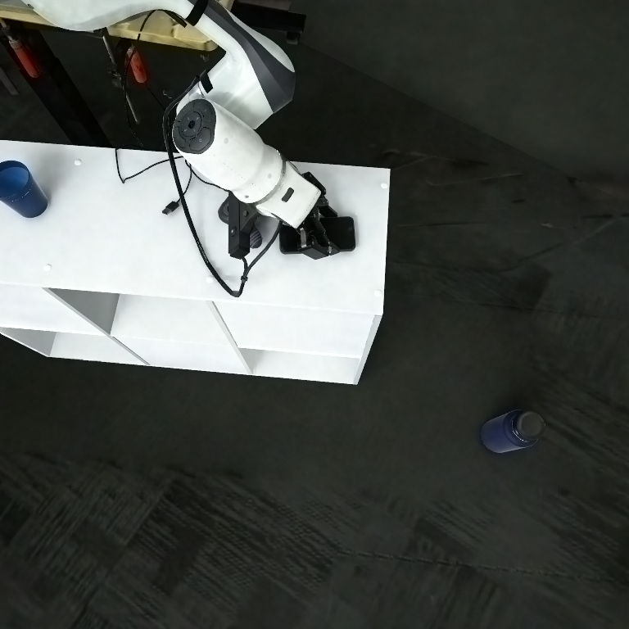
1. The blue cup at [21, 180] — depth?
Options: 36.1 inches | 51.2 inches | 25.5 inches
36.1 inches
2. The spot at [250, 302] — depth?
Options: 23.1 inches | 51.8 inches | 34.6 inches | 15.4 inches
34.6 inches
3. The spot at [249, 325] — depth?
Options: 39.8 inches | 69.3 inches
39.8 inches
4. The blue bottle at [528, 423] — depth?
Options: 22.8 inches | 32.5 inches | 46.1 inches | 16.1 inches
46.1 inches
5. The spot at [229, 217] — depth?
Options: 17.3 inches | 58.3 inches | 107.1 inches | 31.7 inches
31.7 inches
